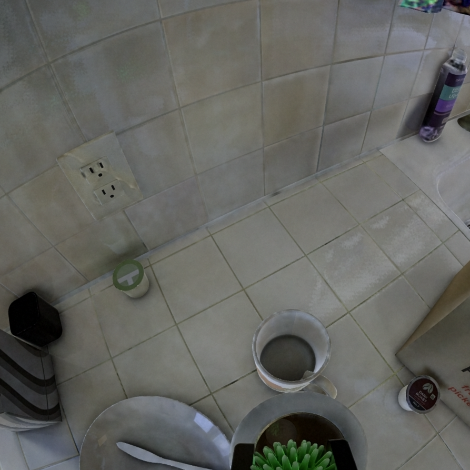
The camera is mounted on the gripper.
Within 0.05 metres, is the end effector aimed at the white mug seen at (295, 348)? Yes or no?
no
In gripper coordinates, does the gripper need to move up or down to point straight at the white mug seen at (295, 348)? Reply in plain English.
To aim directly at the white mug seen at (295, 348), the end effector must shift, in its own frame, down.
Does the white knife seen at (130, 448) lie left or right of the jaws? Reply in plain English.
To grasp the white knife seen at (130, 448), the jaws have to slide left.
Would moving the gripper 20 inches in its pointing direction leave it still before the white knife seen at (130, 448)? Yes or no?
no
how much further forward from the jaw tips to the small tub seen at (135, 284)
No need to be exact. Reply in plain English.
For the fingertips to be even with the small tub seen at (135, 284), the arm must advance 0.33 metres.
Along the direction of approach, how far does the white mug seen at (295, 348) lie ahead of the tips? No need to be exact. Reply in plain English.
Measured along the approach axis, the fingertips are short of the white mug seen at (295, 348) by 0.31 metres.
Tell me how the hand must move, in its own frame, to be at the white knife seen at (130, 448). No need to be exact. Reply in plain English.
In the end effector's frame, the offset from the fingertips to the white knife seen at (130, 448) is 0.18 metres left, 0.21 metres down and 0.21 metres forward.
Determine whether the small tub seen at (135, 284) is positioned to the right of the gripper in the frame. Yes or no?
no
